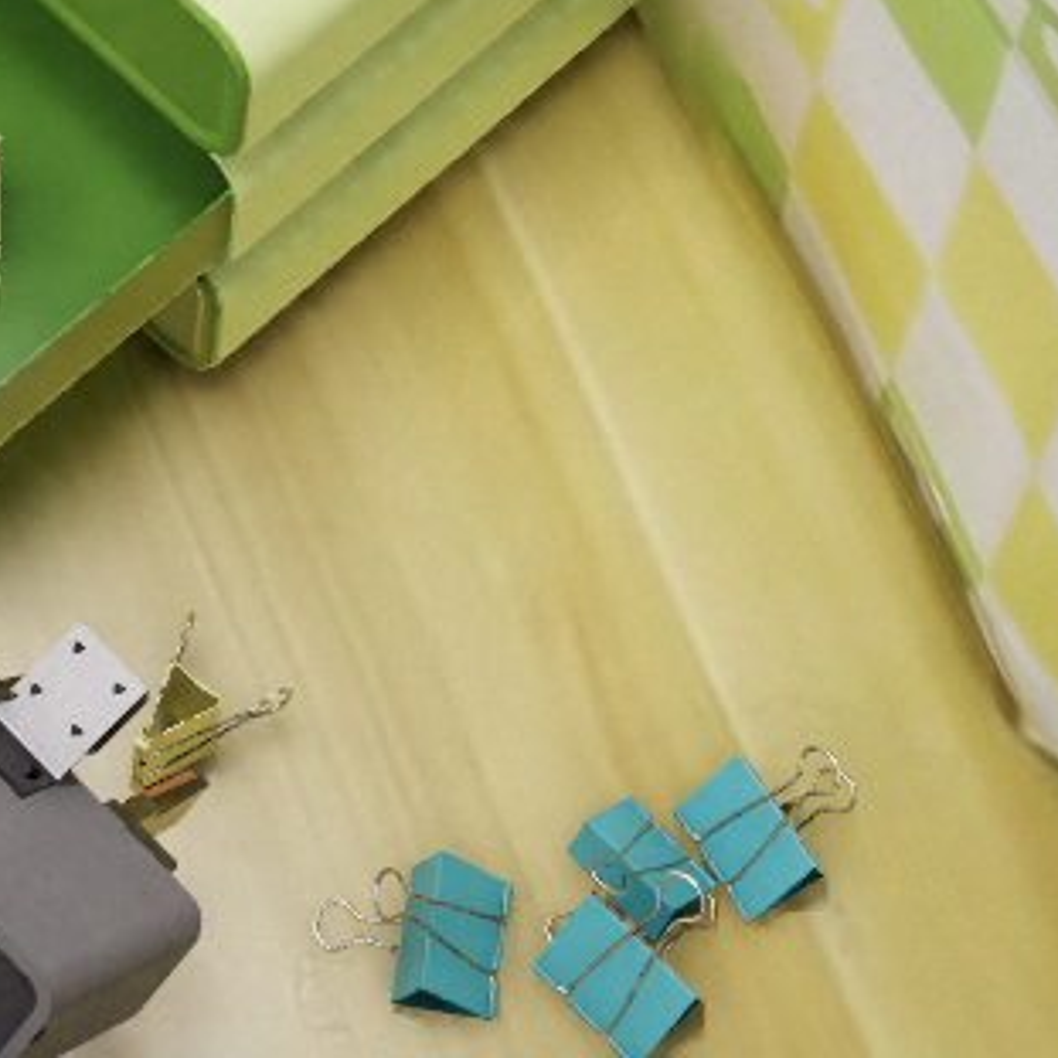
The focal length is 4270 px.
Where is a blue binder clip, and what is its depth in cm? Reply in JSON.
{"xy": [753, 869], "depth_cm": 132.8}
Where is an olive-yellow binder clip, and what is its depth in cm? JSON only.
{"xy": [175, 739], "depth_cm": 130.0}
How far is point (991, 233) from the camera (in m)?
1.27
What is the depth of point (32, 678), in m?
1.16
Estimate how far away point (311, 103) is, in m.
1.28
